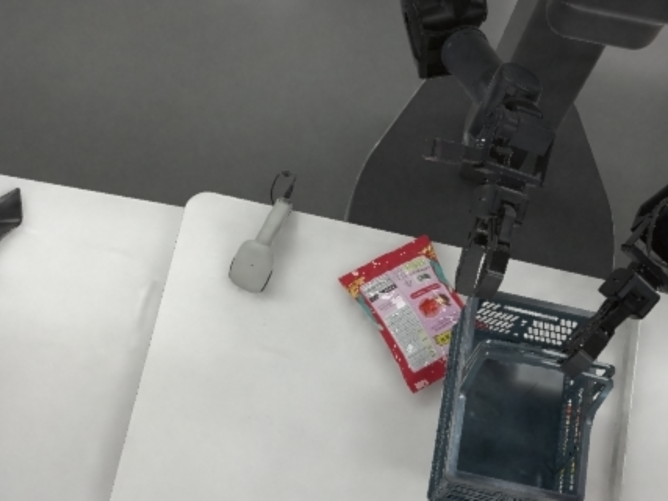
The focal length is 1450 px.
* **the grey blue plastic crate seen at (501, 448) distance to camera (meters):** 2.2
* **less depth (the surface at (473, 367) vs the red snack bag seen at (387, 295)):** surface at (473, 367)
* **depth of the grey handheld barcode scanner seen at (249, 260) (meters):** 2.4
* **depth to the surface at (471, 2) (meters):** 2.3
